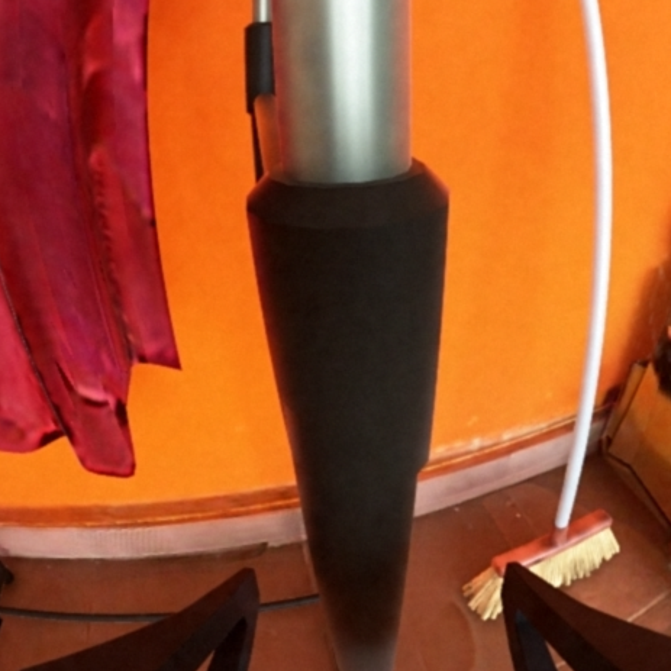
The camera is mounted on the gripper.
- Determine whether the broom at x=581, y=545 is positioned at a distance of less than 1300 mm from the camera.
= Yes.
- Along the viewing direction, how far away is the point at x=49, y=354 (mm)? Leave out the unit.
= 293
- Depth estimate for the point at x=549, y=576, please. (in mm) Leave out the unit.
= 559
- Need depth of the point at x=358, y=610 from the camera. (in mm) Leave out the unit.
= 89
